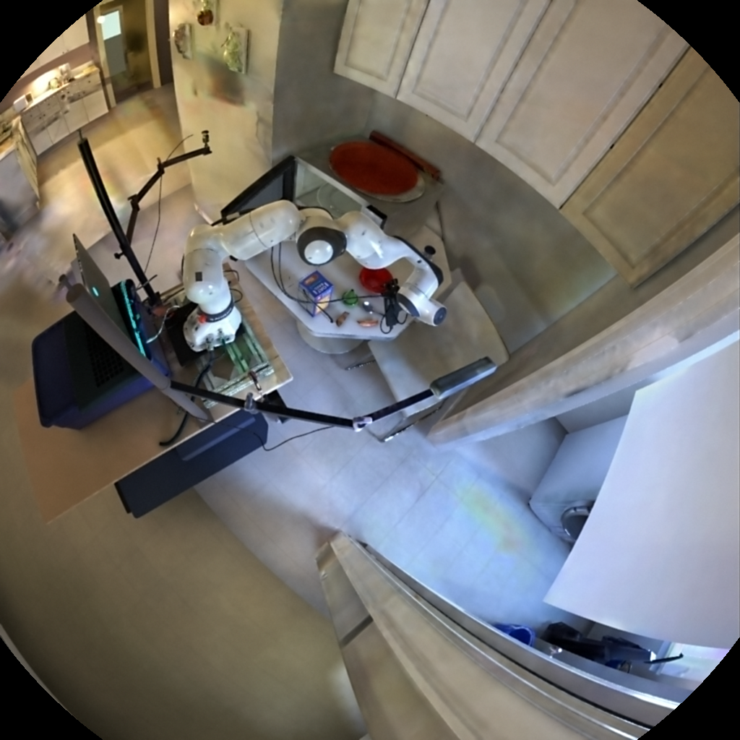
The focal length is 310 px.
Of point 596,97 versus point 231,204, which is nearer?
point 596,97

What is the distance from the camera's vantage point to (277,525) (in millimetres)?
1521

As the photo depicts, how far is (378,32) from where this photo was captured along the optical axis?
628 mm

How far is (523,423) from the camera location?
3.682 ft

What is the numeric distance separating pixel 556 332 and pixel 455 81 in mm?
1073

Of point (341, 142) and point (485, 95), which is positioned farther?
point (341, 142)

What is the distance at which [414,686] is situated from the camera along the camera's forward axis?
0.950 ft

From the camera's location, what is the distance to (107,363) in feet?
2.34

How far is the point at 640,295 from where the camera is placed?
0.66 metres

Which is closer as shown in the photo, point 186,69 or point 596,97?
point 596,97

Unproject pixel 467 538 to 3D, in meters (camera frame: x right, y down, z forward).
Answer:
(0.605, 1.047, 1.704)

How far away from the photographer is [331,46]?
0.75m

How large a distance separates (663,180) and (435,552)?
2009 mm

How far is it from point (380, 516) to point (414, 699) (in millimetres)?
1444

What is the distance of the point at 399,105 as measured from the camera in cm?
110.6

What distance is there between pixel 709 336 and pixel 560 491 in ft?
5.09

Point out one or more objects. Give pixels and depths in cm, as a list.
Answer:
- cupboard door [462, 84]: 64.8 cm
- red oval disc [368, 161]: 118.7 cm
- long reddish brown bar [386, 142]: 127.7 cm

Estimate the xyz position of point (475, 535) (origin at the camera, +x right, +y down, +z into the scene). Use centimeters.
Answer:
(66.8, 104.2, 172.0)
